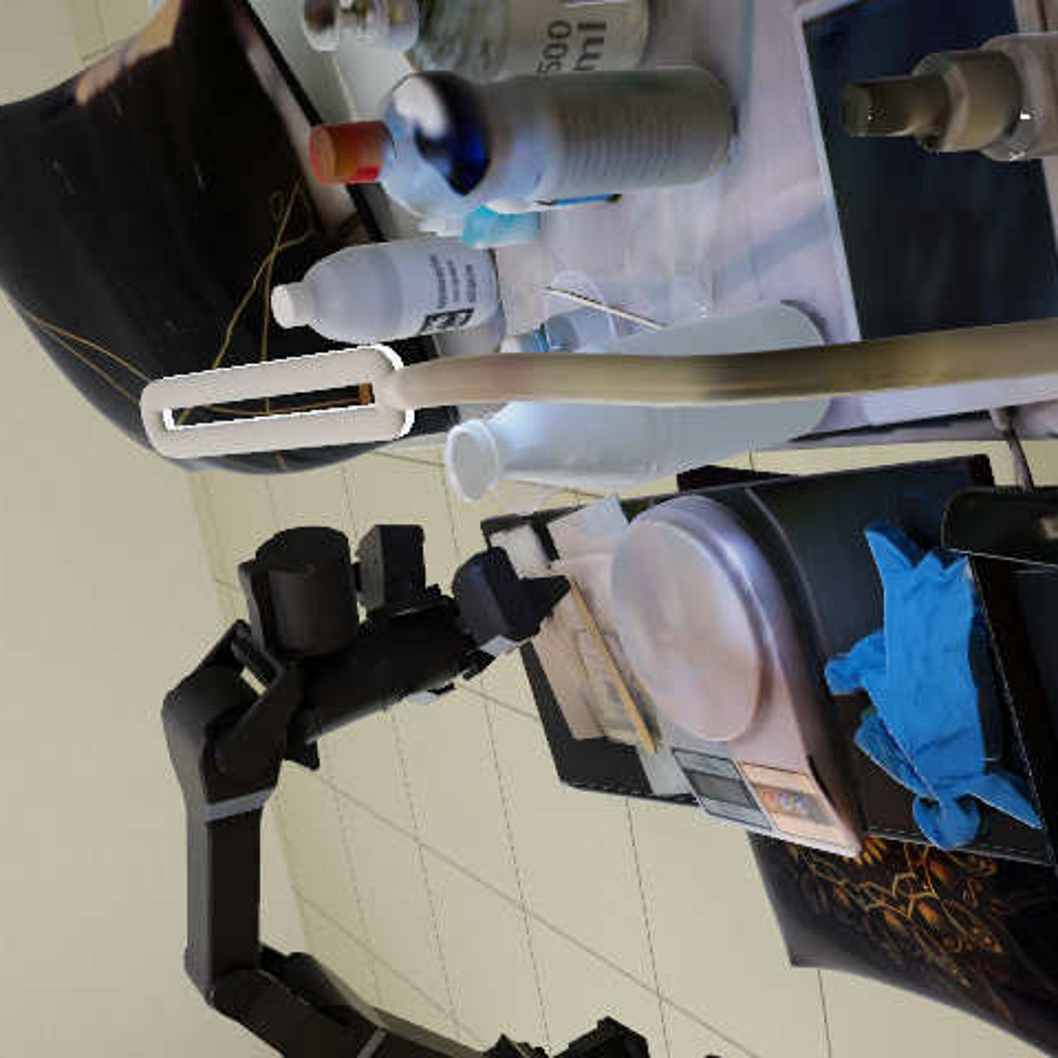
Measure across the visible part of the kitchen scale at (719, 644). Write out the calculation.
Real size ≈ 23.9 cm
Edge pixels: (667, 500), (781, 839)
Size in the image = sqrt((781 - 667)^2 + (839 - 500)^2) = 358 px
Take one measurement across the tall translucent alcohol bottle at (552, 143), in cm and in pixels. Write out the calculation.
Real size ≈ 6.8 cm
Edge pixels: (551, 73), (553, 200)
Size in the image = sqrt((553 - 551)^2 + (200 - 73)^2) = 127 px
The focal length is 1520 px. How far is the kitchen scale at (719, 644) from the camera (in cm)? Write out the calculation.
Depth = focal length * real size / size in the image = 1520 * 23.9 / 358 = 101.5 cm
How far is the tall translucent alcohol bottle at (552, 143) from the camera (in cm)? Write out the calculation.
Depth = focal length * real size / size in the image = 1520 * 6.8 / 127 = 81.4 cm
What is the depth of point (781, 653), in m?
0.90
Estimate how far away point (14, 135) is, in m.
1.38
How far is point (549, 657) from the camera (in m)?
1.18
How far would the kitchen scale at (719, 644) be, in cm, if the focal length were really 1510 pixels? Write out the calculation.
Depth = focal length * real size / size in the image = 1510 * 23.9 / 358 = 100.8 cm
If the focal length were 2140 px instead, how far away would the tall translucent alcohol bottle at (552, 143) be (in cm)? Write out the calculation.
Depth = focal length * real size / size in the image = 2140 * 6.8 / 127 = 114.6 cm
